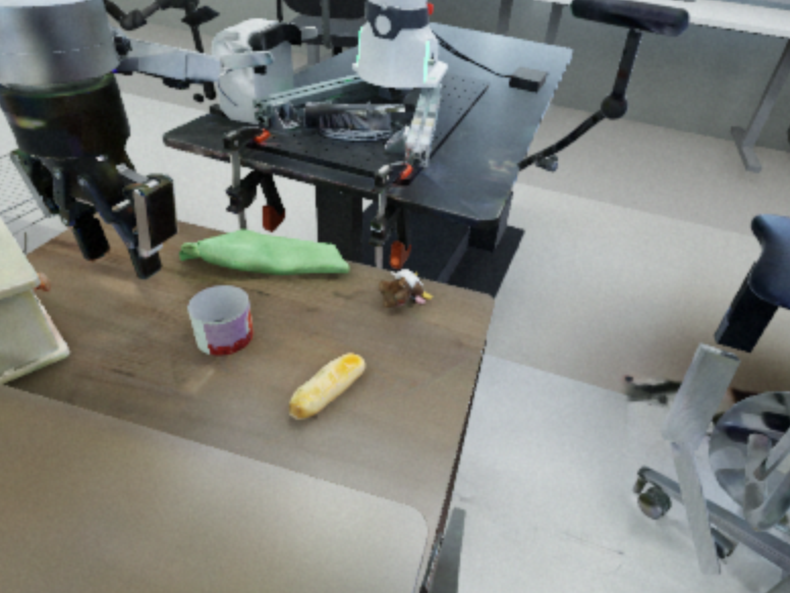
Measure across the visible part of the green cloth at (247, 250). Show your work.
Actual size ≈ 20.8 cm
Edges: (189, 242), (347, 265)
Apparent size = √((347 - 189)² + (265 - 242)²) = 160 px
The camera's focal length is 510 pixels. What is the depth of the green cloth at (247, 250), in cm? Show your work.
Depth = focal length × actual size / apparent size = 510 × 20.8 / 160 = 66.3 cm
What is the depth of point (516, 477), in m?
1.28
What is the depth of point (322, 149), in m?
0.88
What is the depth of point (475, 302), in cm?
71.7
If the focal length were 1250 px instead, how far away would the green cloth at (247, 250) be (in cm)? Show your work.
Depth = focal length × actual size / apparent size = 1250 × 20.8 / 160 = 162.5 cm
